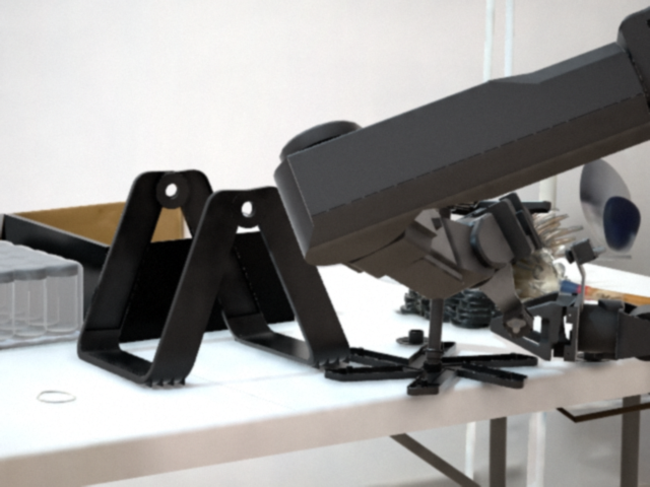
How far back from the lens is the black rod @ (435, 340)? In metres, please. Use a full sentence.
From the lens, the black rod @ (435, 340) is about 2.89m away.
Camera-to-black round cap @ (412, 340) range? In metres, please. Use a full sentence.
The black round cap @ (412, 340) lies at roughly 3.04m from the camera.
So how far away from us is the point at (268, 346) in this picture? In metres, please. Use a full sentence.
In this image, the depth of the point at (268, 346) is roughly 2.99m.
